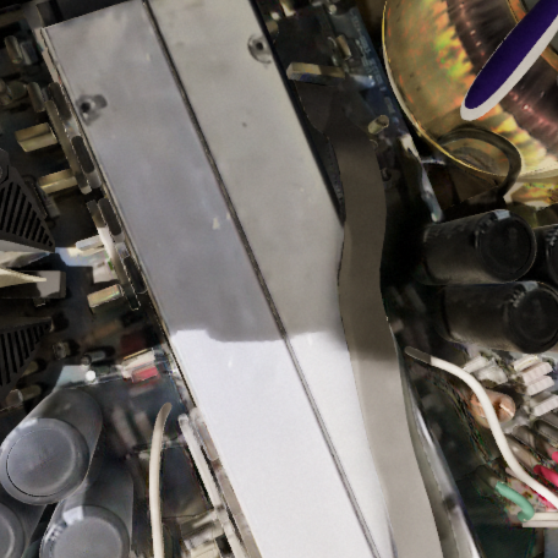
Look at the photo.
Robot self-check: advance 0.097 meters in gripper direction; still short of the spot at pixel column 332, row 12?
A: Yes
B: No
B
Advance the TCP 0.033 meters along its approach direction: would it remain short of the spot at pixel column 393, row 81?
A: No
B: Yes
B
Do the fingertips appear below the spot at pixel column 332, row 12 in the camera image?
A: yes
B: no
A
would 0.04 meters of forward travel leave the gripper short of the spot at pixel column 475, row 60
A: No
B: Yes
A
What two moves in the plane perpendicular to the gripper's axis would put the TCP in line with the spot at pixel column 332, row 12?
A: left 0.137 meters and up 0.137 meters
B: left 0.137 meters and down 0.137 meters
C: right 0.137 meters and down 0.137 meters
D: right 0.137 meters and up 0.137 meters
D
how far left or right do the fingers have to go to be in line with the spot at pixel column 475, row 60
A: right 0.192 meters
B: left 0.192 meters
A
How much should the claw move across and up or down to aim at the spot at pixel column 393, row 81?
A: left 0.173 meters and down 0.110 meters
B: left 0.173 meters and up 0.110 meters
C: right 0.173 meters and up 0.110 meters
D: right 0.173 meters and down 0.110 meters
C
